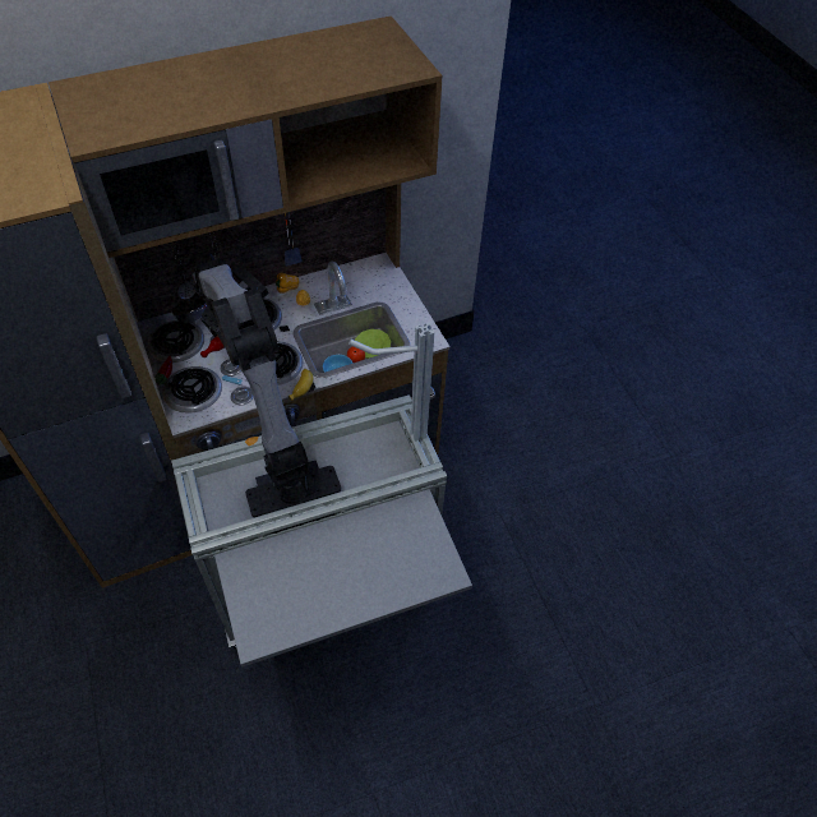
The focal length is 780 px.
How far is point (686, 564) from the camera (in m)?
2.25
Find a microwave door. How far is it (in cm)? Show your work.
Position in the image: (134, 178)
Edges: (90, 207), (233, 175)
Apparent size = √((233 - 90)² + (207 - 175)²) = 147 px
Actual size ≈ 26.6 cm
Depth = focal length × actual size / apparent size = 780 × 26.6 / 147 = 141.1 cm
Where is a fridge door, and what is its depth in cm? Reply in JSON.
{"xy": [125, 501], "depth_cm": 191.2}
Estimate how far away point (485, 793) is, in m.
1.87
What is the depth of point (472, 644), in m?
2.09
